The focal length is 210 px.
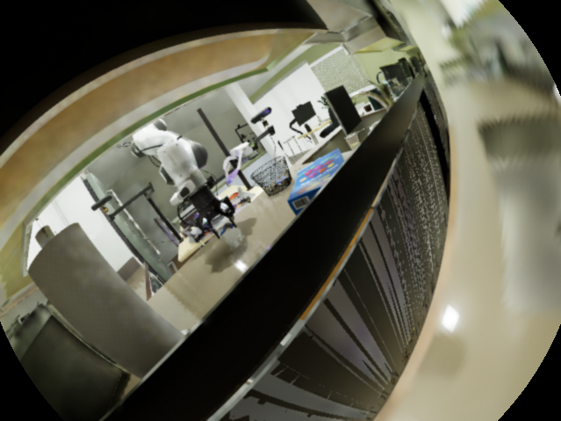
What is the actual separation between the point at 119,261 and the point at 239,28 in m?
1.688

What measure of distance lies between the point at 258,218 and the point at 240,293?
49.7 cm

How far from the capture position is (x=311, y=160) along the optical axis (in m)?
1.111

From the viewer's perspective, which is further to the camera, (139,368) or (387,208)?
(387,208)

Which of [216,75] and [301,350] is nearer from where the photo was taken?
[301,350]

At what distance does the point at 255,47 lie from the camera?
42.1cm

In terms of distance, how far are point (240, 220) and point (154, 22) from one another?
2.381 ft

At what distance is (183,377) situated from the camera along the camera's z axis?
0.179 m

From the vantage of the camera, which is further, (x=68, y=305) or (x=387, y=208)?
(x=387, y=208)

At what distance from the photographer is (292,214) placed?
23.60 inches

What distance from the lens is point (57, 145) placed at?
0.195 meters

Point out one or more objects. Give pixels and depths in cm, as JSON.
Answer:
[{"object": "black basket", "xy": [288, 177], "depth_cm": 85.1}, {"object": "paper towel roll", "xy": [117, 311], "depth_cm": 20.9}]

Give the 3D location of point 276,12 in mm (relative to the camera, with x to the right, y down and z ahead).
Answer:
(-10, -444, 319)

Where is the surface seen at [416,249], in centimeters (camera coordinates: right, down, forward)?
(53.8, 15.3, 69.3)

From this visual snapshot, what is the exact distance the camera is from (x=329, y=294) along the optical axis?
0.356 metres

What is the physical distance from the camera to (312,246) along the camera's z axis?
0.316 metres

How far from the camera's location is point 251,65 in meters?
0.548

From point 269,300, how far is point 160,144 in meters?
0.736
